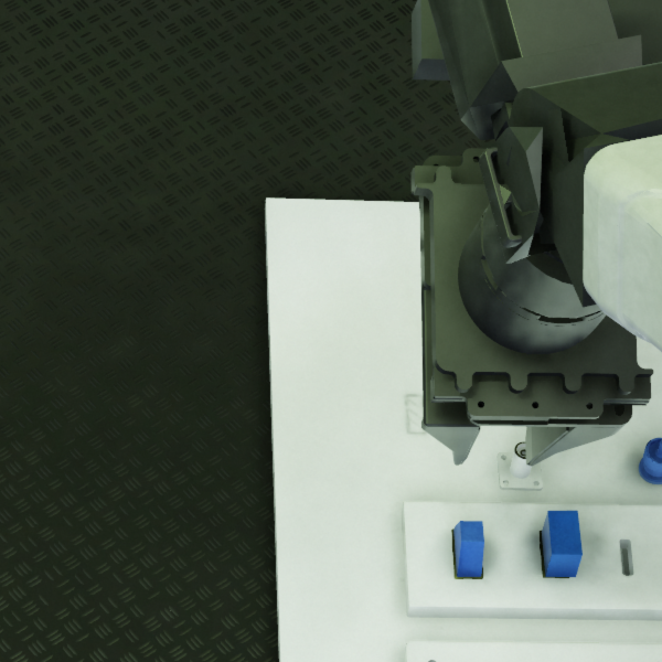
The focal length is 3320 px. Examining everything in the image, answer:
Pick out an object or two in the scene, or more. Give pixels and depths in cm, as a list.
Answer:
- small blue block (463, 546): 131.3 cm
- small round blue connector (659, 455): 135.8 cm

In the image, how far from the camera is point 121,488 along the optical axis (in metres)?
1.352

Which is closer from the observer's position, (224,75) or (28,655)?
(28,655)

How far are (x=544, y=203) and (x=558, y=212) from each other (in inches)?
0.49

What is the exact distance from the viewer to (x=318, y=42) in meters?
1.502

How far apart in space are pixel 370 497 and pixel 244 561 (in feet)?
0.192

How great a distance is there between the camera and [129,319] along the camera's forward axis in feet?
4.600

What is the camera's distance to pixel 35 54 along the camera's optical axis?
1483 mm

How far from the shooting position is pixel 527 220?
1.054 m

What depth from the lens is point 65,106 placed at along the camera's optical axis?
1.467m

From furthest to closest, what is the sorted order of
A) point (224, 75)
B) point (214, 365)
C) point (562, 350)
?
point (224, 75), point (214, 365), point (562, 350)

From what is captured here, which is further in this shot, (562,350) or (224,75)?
(224,75)

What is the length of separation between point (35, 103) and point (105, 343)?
133 millimetres

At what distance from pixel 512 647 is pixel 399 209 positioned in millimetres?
227

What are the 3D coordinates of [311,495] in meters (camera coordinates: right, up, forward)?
(-0.008, -0.067, 1.348)

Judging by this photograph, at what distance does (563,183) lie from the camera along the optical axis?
1.035 m

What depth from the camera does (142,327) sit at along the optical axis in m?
1.400

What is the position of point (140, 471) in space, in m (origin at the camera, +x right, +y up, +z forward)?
(-0.078, -0.057, 1.357)
